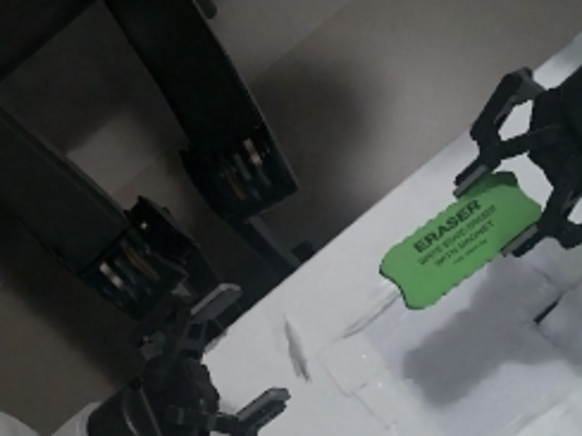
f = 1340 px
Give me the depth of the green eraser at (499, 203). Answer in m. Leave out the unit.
1.05

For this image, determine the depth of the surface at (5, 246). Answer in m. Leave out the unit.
2.08

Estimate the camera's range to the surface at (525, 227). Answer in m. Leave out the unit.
1.04

